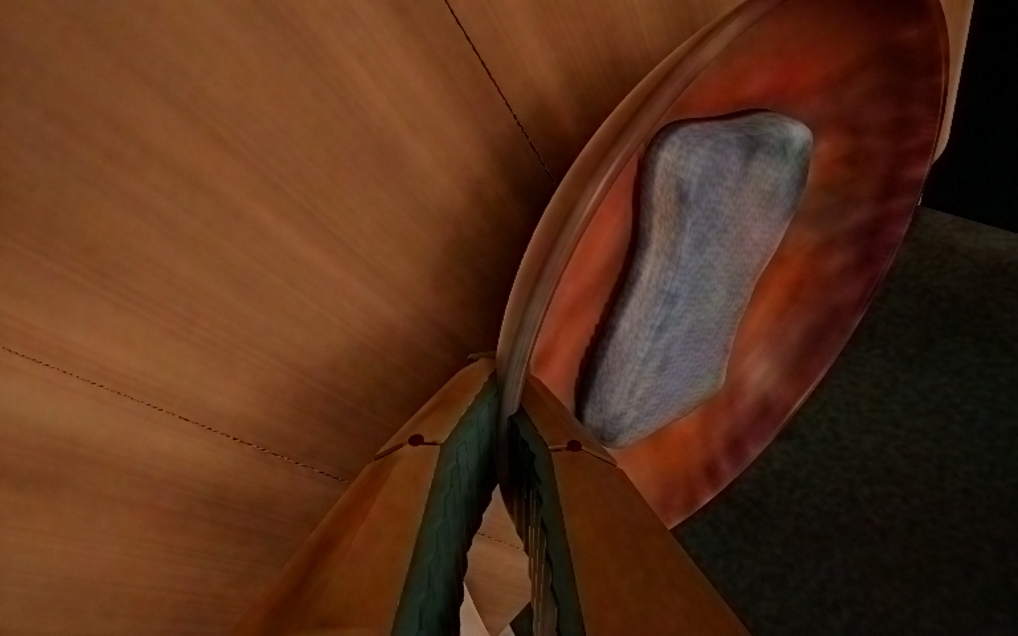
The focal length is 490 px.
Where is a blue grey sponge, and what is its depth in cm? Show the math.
Pixel: (678, 359)
Opposite edges: (650, 434), (742, 110)
Size in pixels = sqrt((742 - 650)^2 + (434 - 110)^2) = 337 px
Physical size ≈ 12.3 cm
Distance = focal length * physical size / size in pixels = 490 * 12.3 / 337 = 17.9 cm
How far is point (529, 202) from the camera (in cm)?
18.9
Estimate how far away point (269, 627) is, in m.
0.073
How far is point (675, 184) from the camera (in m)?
0.144
